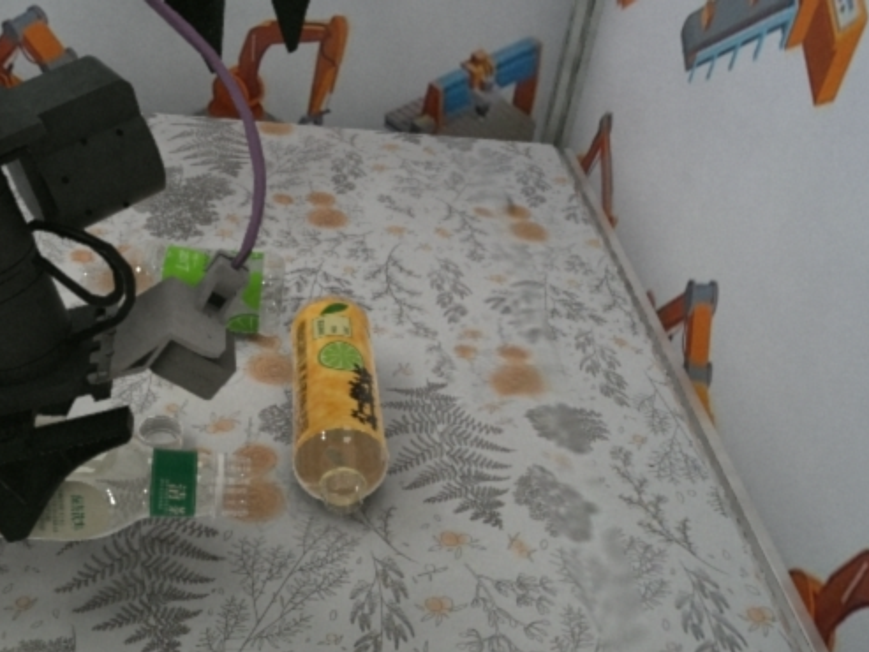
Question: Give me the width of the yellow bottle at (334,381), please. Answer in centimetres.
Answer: approx. 6.0cm

